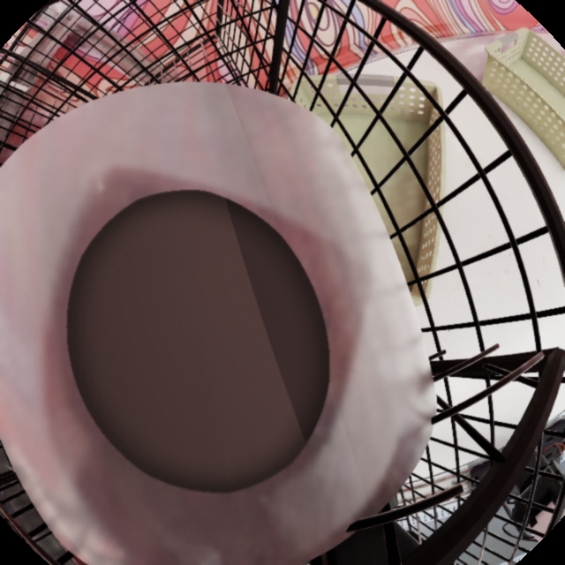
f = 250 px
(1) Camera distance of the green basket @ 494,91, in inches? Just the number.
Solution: 9.0
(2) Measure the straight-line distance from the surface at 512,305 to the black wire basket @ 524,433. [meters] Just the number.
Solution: 0.373
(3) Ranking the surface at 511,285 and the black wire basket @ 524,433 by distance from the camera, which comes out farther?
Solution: surface at 511,285
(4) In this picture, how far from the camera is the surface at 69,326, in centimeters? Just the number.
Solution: 1.8
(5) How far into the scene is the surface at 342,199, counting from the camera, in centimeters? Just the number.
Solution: 2.4
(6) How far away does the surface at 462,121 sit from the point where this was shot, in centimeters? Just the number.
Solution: 26.9
